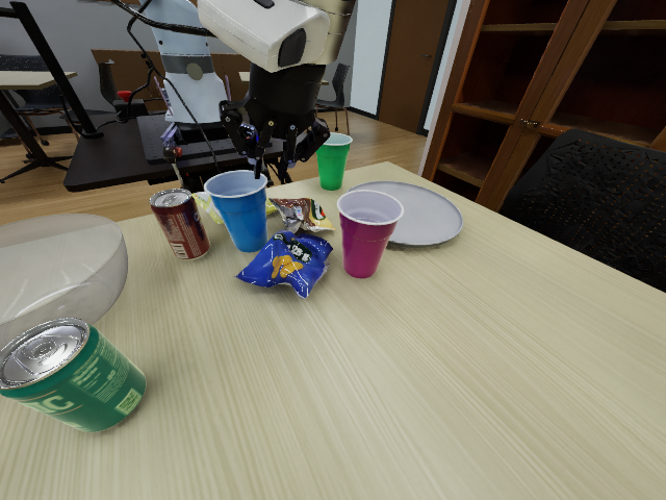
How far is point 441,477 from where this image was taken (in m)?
0.212

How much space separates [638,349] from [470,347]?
22.4cm

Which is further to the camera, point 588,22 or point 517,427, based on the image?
point 588,22

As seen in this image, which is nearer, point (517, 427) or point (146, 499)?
point (146, 499)

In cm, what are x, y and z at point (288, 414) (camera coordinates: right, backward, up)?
(-4.4, -24.3, -16.5)

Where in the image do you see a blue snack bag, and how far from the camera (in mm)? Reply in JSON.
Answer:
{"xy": [306, 250], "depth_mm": 385}

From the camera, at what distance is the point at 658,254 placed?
543mm

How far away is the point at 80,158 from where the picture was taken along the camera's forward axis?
569 mm

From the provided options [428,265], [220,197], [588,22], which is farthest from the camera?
[588,22]

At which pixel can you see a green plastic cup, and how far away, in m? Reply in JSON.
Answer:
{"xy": [332, 176], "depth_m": 0.590}

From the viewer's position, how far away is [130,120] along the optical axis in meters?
0.836

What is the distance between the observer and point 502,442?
9.20 inches

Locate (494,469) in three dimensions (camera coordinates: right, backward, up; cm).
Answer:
(14.6, -21.8, -19.8)

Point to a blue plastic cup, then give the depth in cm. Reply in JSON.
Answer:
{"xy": [249, 198], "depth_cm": 35.0}

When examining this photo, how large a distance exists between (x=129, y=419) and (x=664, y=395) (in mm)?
574

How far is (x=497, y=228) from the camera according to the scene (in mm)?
521

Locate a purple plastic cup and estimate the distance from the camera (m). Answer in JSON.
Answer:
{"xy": [367, 217], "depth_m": 0.389}

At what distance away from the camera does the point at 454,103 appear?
1.240 meters

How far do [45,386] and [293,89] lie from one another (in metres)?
0.307

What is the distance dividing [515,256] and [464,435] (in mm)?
346

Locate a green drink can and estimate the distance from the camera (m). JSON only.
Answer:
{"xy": [82, 383], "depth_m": 0.184}

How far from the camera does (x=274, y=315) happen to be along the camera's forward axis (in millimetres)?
331

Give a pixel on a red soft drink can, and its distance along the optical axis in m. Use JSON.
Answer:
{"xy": [171, 204], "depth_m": 0.344}
